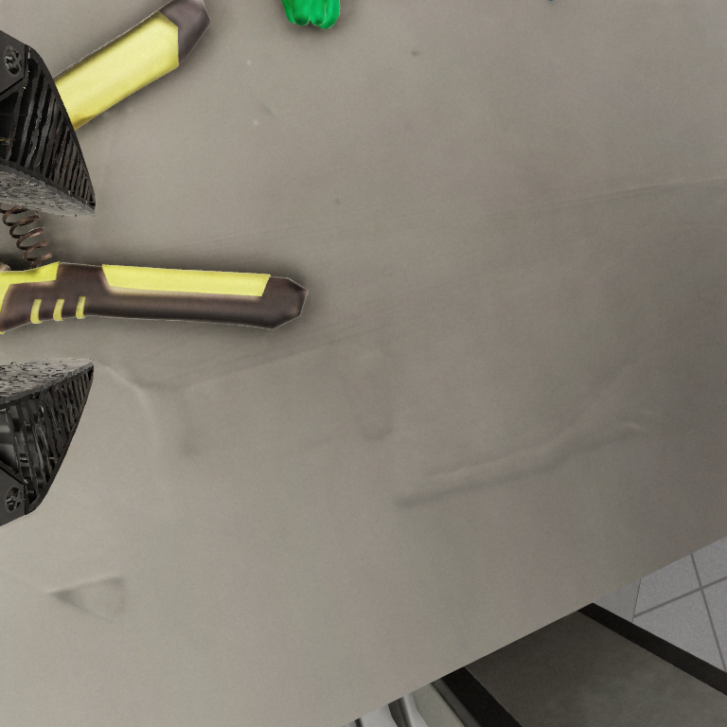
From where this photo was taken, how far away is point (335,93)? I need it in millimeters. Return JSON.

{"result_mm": 286}

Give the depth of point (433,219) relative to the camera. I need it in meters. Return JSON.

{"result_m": 0.292}

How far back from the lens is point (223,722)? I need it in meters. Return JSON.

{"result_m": 0.264}

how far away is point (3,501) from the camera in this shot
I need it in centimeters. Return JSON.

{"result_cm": 14.2}

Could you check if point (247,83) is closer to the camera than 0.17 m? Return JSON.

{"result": false}

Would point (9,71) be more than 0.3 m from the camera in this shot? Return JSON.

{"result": false}

